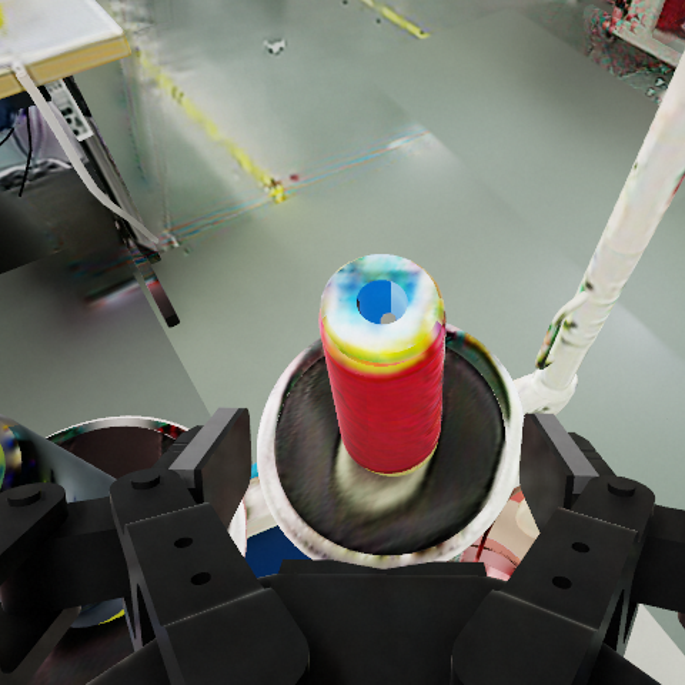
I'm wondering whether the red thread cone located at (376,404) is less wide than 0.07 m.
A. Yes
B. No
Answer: A
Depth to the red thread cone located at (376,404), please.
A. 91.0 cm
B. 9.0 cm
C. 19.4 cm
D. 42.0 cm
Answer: C
